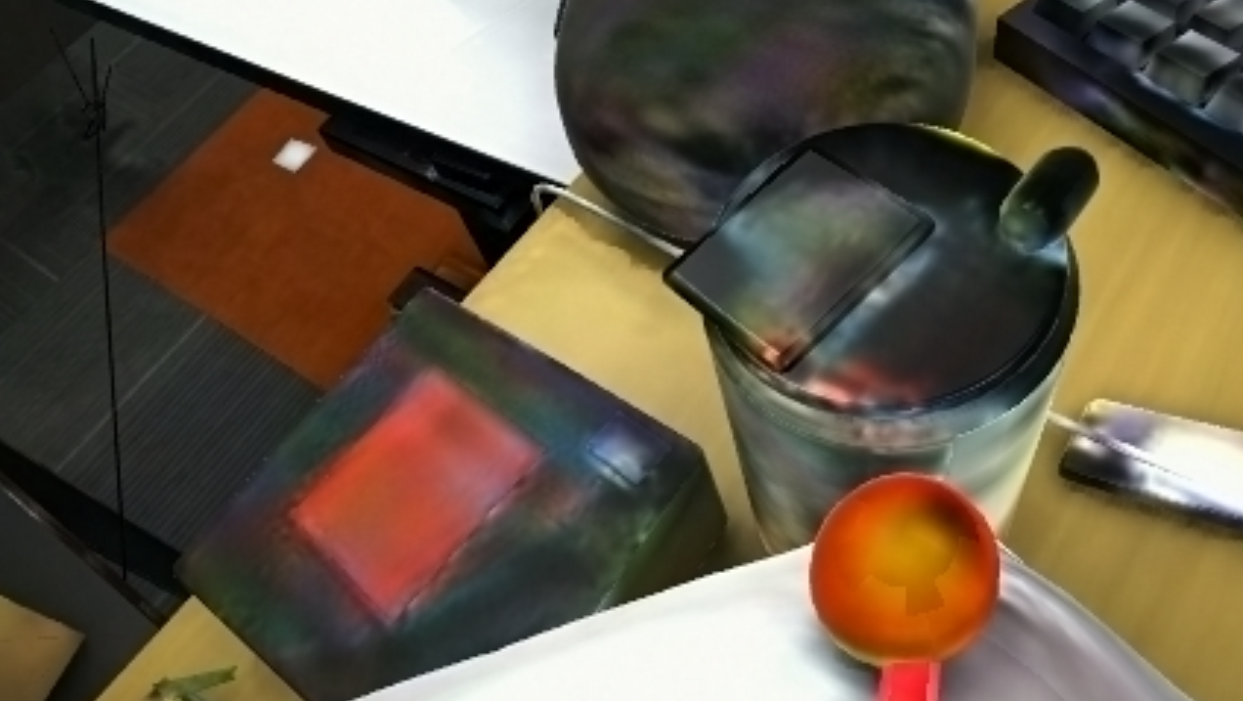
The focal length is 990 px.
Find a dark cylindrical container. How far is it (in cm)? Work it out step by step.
Position in the image: (828, 312)
Endpoints: (704, 319), (1060, 371)
Size in the image = sqrt((1060 - 704)**2 + (371 - 319)**2) = 360 px
Physical size ~ 7.2 cm
Distance = focal length * physical size / size in the image = 990 * 7.2 / 360 = 19.8 cm
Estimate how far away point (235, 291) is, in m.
1.485
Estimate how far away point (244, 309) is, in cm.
146.0
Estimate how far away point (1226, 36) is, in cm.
35.6
